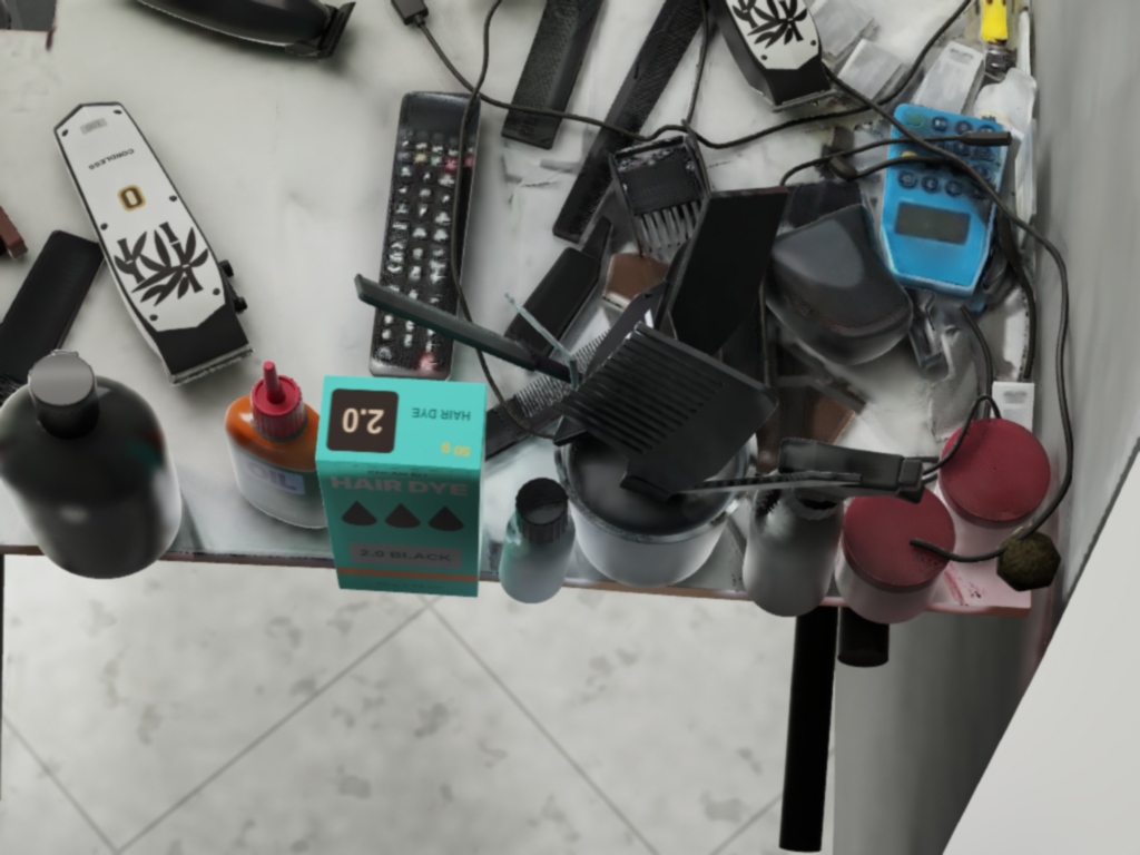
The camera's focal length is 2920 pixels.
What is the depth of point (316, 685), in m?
2.533
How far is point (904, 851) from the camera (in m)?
1.992
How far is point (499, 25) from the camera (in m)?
1.643
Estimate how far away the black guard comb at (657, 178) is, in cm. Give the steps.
Actual span ≈ 5.6 cm
Endpoints: (648, 142), (673, 241)
Span in the image = √((673 − 648)² + (241 − 142)²) = 102 px
Distance from the camera = focal length × actual span / span in the image = 2920 × 5.6 / 102 = 160.3 cm
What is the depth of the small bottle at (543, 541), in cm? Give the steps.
Actual span ≈ 3.4 cm
Endpoints: (505, 533), (571, 548)
Span in the image = √((571 − 505)² + (548 − 533)²) = 68 px
Distance from the camera = focal length × actual span / span in the image = 2920 × 3.4 / 68 = 146.0 cm
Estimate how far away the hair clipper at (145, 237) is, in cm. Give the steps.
Actual span ≈ 5.1 cm
Endpoints: (104, 256), (193, 216)
Span in the image = √((193 − 104)² + (256 − 216)²) = 98 px
Distance from the camera = focal length × actual span / span in the image = 2920 × 5.1 / 98 = 152.0 cm
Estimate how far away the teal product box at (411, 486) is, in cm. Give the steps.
Actual span ≈ 7.6 cm
Endpoints: (319, 481), (484, 490)
Span in the image = √((484 − 319)² + (490 − 481)²) = 165 px
Distance from the camera = focal length × actual span / span in the image = 2920 × 7.6 / 165 = 134.5 cm
